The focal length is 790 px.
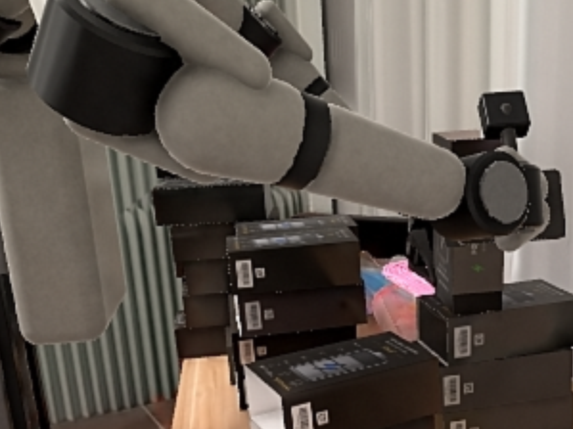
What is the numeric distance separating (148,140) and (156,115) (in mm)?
24

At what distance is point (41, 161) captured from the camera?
81.9 cm

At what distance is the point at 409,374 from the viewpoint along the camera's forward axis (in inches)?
31.05

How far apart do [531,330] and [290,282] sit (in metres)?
0.329

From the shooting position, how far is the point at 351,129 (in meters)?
0.521

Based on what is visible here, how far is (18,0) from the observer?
711 mm

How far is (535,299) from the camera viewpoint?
0.953 metres

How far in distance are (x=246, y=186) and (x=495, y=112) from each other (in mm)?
577

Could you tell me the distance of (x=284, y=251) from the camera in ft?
3.514

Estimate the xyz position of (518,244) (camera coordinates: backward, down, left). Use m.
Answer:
(-0.640, 0.025, -0.191)

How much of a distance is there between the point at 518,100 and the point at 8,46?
0.481m

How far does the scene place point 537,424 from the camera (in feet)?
3.150

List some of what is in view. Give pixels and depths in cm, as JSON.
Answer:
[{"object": "black printed box", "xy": [476, 274], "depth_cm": 91.0}]

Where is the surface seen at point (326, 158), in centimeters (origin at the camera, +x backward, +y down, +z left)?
(-51.5, -3.6, -2.7)

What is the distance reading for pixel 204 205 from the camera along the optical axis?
126.7 centimetres
